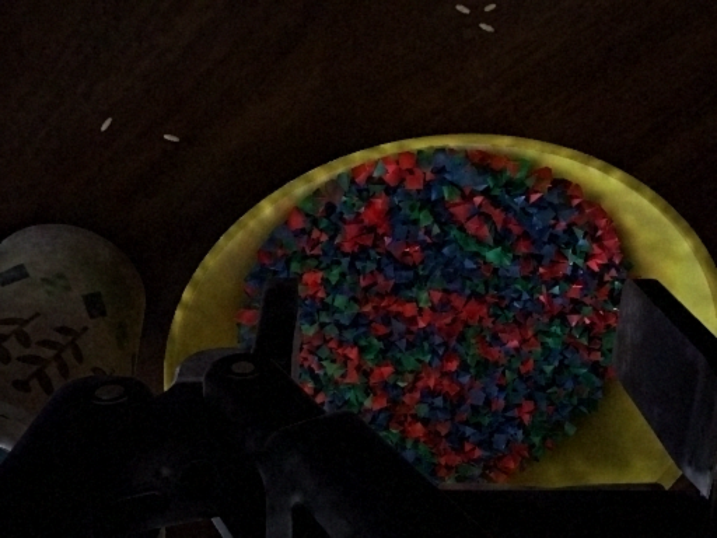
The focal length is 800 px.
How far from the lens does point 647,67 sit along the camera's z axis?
0.27 metres

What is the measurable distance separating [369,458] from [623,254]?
203 millimetres

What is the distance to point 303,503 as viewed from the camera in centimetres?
9.2

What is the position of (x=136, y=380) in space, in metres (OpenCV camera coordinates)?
(-0.032, 0.016, 0.115)

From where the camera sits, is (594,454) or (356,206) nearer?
(356,206)

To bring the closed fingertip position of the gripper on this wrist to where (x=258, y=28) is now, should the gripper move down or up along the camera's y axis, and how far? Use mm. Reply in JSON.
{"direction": "up", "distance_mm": 87}

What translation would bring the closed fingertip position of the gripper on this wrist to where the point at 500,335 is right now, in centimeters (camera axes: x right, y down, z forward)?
(3.1, 1.6, 12.0)

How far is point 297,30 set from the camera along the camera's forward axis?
0.867ft

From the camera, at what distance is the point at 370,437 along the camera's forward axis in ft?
0.31

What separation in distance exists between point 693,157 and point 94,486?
0.26 m

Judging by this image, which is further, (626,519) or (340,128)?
(340,128)

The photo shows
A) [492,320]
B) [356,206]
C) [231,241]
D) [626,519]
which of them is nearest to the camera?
[626,519]

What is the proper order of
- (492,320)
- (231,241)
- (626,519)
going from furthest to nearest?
1. (492,320)
2. (231,241)
3. (626,519)

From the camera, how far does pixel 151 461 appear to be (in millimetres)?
113

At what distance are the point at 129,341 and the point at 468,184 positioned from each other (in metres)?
0.12

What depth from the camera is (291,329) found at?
13.7 cm

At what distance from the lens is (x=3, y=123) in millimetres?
277

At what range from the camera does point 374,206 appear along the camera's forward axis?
0.26 metres

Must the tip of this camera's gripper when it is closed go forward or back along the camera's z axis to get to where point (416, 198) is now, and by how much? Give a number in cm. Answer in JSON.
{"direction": "forward", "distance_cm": 8.7}

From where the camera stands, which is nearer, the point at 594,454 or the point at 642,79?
the point at 642,79

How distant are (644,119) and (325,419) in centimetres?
22.4

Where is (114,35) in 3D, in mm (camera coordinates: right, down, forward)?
(-80, -76, 263)

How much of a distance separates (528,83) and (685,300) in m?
0.09

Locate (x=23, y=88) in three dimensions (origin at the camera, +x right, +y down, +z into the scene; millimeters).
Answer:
(-113, -61, 271)

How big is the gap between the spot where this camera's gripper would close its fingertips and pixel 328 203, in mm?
103

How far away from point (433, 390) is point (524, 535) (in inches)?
8.31

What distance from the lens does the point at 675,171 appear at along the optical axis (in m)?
0.29
